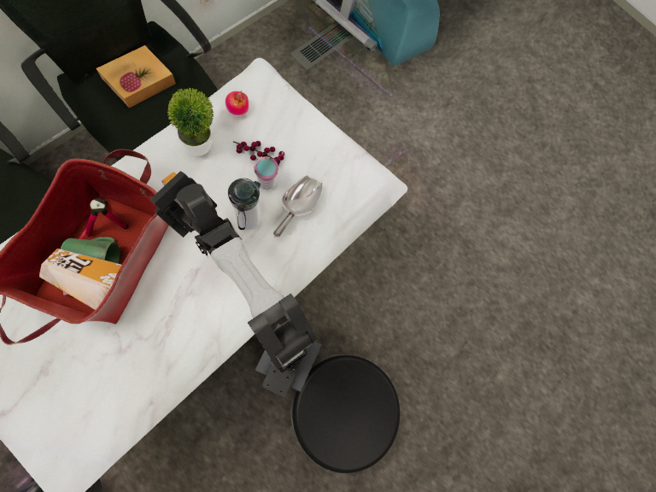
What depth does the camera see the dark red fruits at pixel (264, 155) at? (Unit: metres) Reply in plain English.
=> 1.21 meters from the camera.
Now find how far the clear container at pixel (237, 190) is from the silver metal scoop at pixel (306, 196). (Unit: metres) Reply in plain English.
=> Looks like 0.29 meters.
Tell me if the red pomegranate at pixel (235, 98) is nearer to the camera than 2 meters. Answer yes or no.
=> Yes
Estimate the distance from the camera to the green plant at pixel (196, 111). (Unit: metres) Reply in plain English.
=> About 1.00 meters.
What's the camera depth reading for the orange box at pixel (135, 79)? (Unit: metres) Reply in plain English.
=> Somewhere near 1.48 meters.
